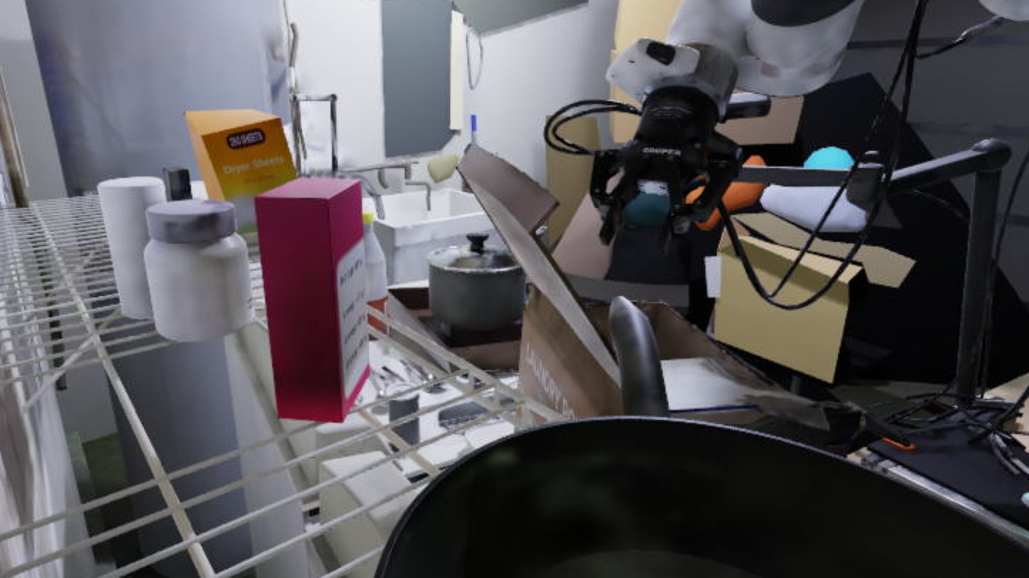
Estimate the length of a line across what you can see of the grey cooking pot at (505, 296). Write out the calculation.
True span ≈ 10.8 cm
Edges: (475, 330), (477, 273)
Apparent span = √((477 − 475)² + (330 − 273)²) = 57 px
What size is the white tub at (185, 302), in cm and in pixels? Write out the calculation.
True span ≈ 7.4 cm
Edges: (194, 243), (205, 339)
Apparent span = √((205 − 194)² + (339 − 243)²) = 97 px
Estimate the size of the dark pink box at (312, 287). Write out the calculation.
True span ≈ 14.0 cm
Edges: (307, 178), (319, 421)
Apparent span = √((319 − 307)² + (421 − 178)²) = 243 px
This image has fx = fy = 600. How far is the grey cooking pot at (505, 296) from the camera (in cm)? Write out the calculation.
Depth = focal length × true span ÷ apparent span = 600 × 10.8 ÷ 57 = 113.7 cm
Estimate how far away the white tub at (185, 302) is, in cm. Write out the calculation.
Depth = focal length × true span ÷ apparent span = 600 × 7.4 ÷ 97 = 45.8 cm
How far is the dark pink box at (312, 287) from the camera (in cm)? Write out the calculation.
Depth = focal length × true span ÷ apparent span = 600 × 14.0 ÷ 243 = 34.6 cm
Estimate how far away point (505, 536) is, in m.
0.221
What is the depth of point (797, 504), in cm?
22.3
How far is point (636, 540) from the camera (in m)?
0.239
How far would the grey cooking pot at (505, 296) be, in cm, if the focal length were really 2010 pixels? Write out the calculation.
Depth = focal length × true span ÷ apparent span = 2010 × 10.8 ÷ 57 = 380.8 cm
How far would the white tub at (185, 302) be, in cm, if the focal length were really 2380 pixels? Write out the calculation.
Depth = focal length × true span ÷ apparent span = 2380 × 7.4 ÷ 97 = 181.6 cm
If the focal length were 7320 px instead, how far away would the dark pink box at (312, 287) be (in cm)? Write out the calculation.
Depth = focal length × true span ÷ apparent span = 7320 × 14.0 ÷ 243 = 421.7 cm
